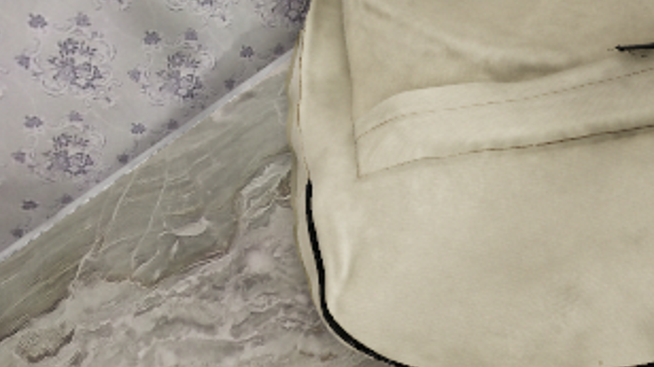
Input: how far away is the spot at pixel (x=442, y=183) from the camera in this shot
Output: The z-distance from the camera to the spot at pixel (x=442, y=183) is 16.1 in.
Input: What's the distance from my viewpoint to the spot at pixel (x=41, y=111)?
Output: The distance from the camera to the spot at pixel (x=41, y=111) is 20.2 in.
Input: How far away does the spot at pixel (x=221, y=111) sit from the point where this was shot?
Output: The range from the camera to the spot at pixel (x=221, y=111) is 22.1 in.
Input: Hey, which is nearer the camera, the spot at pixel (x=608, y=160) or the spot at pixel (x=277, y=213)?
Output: From the camera's viewpoint, the closer of the spot at pixel (x=608, y=160) and the spot at pixel (x=277, y=213) is the spot at pixel (x=608, y=160).
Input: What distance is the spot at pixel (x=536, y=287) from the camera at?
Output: Looking through the camera, the spot at pixel (x=536, y=287) is about 14.1 in away.
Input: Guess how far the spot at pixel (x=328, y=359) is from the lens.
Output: The z-distance from the camera to the spot at pixel (x=328, y=359) is 16.0 in.
